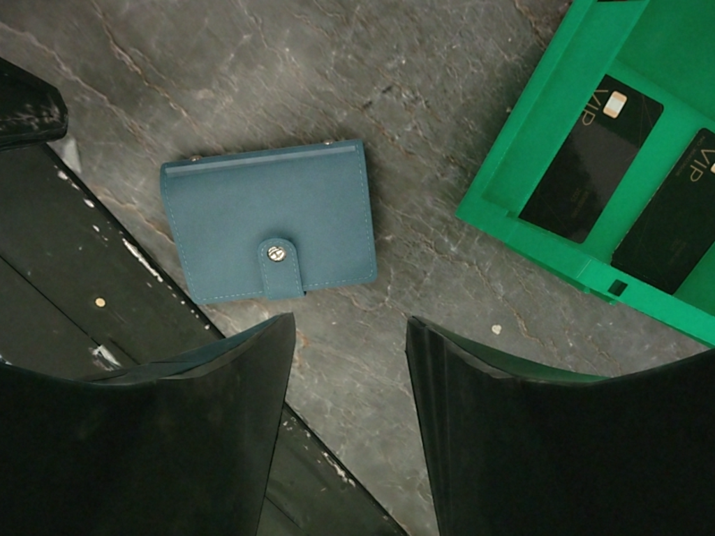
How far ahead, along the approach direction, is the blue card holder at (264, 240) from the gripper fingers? That'd be 6 centimetres.
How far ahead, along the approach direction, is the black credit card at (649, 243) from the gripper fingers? That'd be 9 centimetres.
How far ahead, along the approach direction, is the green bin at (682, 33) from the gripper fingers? That'd be 10 centimetres.
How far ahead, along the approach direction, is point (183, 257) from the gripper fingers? That'd be 6 centimetres.
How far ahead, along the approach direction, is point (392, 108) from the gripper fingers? That'd be 12 centimetres.
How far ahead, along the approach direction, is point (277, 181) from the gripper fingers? That'd be 8 centimetres.
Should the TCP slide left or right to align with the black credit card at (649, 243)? Right, judging by the image.
